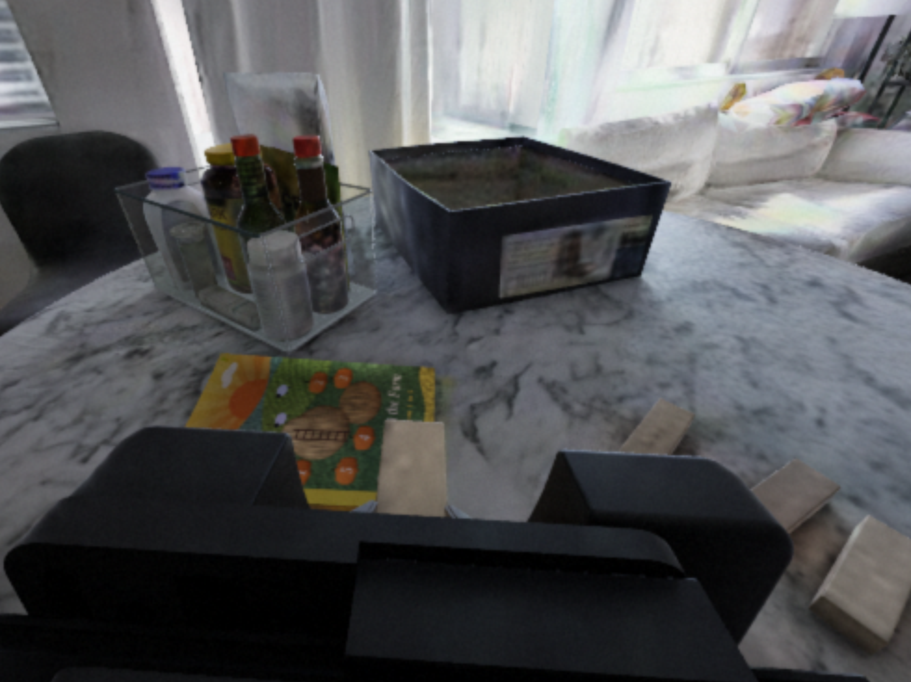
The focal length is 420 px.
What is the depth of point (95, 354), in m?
0.423
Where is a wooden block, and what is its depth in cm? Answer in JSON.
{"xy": [409, 480], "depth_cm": 15.5}
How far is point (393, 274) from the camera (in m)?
0.552
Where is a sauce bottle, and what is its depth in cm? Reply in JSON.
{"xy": [316, 184], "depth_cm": 39.8}
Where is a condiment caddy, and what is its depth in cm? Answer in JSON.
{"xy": [294, 301], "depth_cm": 39.6}
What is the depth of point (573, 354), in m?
0.405
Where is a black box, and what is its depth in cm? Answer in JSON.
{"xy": [582, 209], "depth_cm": 44.9}
